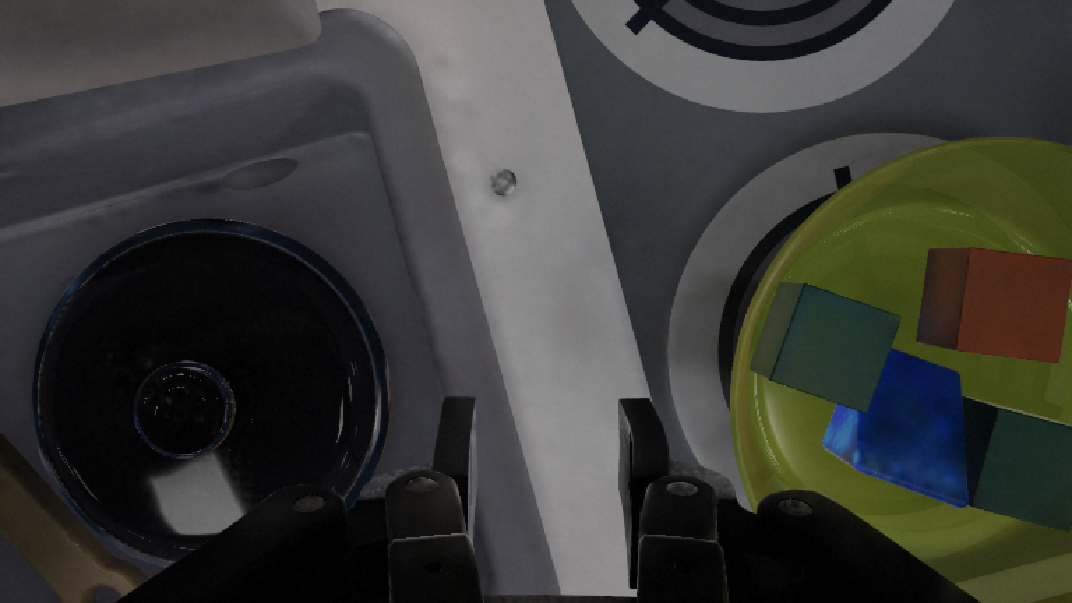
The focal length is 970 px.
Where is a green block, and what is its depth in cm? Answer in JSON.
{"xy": [817, 342], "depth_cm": 23.6}
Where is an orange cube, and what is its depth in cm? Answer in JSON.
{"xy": [1028, 298], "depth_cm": 23.4}
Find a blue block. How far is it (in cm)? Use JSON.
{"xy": [913, 415], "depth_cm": 24.4}
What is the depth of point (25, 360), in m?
0.339
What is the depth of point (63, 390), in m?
0.322
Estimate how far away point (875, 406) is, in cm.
24.3
